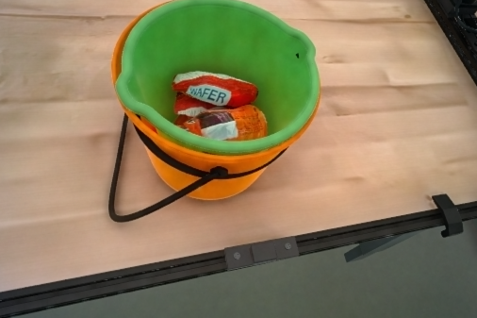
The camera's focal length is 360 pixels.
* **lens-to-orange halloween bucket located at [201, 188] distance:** 35 cm
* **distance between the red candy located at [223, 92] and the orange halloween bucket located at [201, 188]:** 10 cm
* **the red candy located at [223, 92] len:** 9 cm
